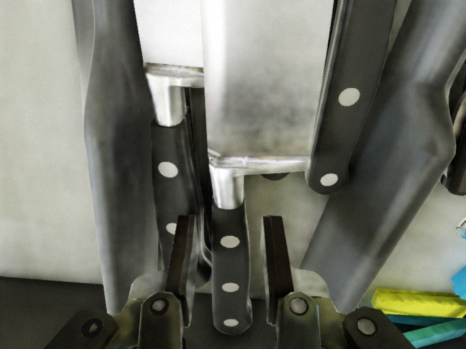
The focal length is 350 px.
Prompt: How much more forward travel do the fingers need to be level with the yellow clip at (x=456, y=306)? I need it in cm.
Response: Approx. 1.0cm.

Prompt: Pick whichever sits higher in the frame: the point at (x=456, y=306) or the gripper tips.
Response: The gripper tips.

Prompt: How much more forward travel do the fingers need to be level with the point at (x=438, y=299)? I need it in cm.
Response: Approx. 1.3cm.

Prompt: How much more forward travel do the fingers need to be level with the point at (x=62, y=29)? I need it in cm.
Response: Approx. 2.1cm.

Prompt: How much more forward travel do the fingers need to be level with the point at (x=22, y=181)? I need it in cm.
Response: Approx. 2.2cm.

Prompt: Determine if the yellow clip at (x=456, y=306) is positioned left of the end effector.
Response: Nope.

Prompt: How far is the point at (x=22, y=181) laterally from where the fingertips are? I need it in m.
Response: Left by 0.095m.

